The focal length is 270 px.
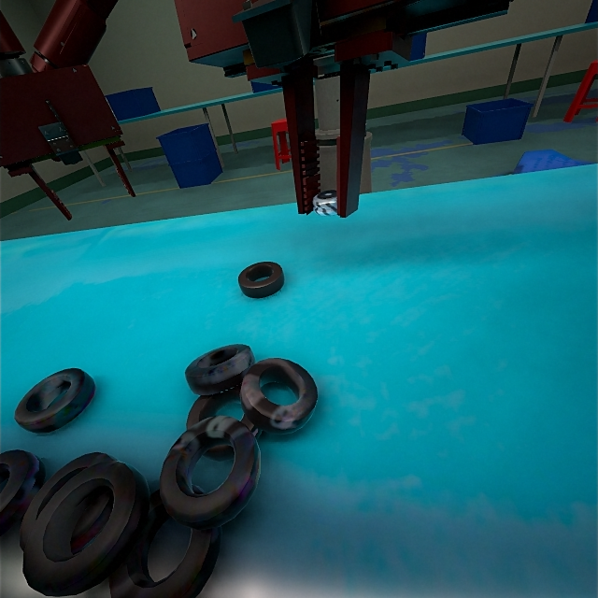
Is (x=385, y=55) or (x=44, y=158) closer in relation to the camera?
(x=385, y=55)

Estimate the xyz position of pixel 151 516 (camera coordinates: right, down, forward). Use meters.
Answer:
(-0.054, 0.080, 0.100)

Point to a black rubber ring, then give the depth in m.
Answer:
[84,387], 0.155 m

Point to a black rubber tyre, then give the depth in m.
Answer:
(268, 285), 0.200 m

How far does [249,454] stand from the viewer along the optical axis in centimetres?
9.8

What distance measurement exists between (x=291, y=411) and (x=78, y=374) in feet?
0.44

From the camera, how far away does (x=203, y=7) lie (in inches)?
5.65

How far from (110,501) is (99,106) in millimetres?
499

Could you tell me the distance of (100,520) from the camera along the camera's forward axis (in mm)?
103

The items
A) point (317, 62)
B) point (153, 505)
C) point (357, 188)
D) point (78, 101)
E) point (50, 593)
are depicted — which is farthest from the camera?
point (317, 62)

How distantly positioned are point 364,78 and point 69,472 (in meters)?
0.23

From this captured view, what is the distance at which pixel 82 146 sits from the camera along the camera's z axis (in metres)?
0.40

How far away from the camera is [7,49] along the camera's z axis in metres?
0.32

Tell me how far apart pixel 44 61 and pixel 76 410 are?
73.2 cm

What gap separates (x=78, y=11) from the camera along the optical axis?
50.1cm

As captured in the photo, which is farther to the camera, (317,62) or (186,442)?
(317,62)

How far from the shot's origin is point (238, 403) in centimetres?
14.0

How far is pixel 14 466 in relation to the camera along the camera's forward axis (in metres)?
0.12

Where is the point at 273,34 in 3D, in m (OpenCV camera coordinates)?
(-0.010, -0.104, 0.107)
